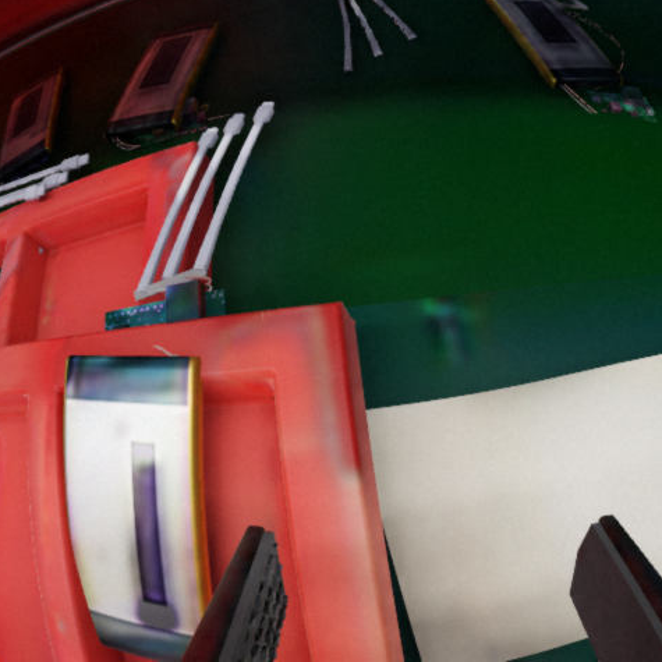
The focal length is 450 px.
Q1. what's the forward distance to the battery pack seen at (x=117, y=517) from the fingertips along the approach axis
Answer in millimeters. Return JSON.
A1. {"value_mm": 28}

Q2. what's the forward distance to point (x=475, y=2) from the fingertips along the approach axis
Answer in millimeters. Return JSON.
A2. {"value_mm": 252}

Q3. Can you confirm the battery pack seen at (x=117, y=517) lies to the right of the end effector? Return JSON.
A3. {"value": false}

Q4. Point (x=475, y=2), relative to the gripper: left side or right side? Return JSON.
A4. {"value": "right"}

